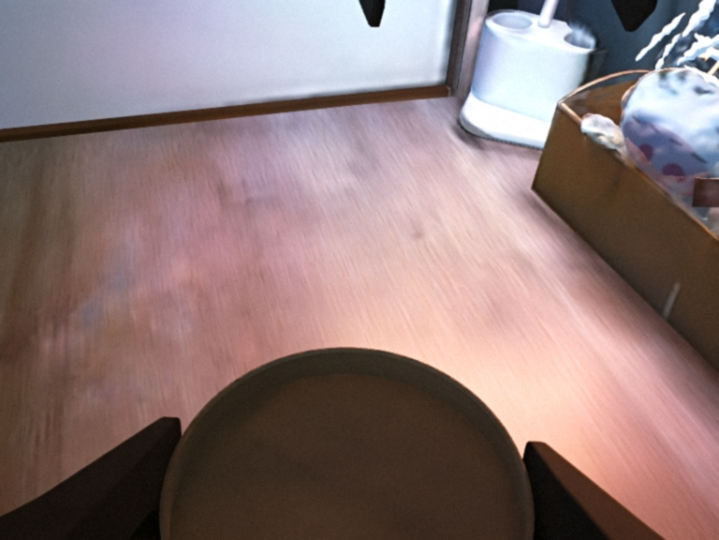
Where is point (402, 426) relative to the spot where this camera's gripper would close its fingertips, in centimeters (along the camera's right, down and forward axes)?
(0.9, -0.4, 0.5)

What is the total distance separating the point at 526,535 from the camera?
9.7 centimetres

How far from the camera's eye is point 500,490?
11.0 cm

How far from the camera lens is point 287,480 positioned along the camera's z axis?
0.110 metres

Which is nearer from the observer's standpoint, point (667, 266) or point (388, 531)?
point (388, 531)

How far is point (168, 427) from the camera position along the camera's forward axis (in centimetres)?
10.4

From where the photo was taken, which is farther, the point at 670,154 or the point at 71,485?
the point at 670,154

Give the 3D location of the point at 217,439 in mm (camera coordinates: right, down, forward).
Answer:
(-24, 28, 115)

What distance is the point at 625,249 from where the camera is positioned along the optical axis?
0.424 metres

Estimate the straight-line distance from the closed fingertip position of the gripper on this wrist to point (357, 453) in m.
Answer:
0.001

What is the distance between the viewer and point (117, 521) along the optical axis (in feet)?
0.275

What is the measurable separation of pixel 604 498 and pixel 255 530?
5.1 centimetres

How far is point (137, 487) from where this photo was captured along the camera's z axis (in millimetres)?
90

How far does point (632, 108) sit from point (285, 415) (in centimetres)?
34.8

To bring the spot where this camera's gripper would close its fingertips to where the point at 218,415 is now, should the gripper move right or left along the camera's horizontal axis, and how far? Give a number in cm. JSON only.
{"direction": "left", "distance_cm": 2.3}

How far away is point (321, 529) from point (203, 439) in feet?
0.084

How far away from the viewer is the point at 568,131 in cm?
46.2

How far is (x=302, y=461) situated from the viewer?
0.369ft

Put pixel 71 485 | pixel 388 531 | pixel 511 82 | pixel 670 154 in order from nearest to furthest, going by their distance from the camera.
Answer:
pixel 71 485, pixel 388 531, pixel 670 154, pixel 511 82

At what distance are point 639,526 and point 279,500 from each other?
0.053 m

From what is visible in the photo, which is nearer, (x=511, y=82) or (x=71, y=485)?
(x=71, y=485)

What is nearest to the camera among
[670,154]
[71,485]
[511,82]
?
[71,485]

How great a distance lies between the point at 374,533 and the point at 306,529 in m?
0.010

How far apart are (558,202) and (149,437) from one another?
0.421 m

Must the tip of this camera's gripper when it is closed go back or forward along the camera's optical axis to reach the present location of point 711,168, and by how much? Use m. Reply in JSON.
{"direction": "forward", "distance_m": 0.253}

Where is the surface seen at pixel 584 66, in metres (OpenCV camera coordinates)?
(0.172, -0.156, 0.523)

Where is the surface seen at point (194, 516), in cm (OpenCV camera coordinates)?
(-2.5, 3.8, 10.5)
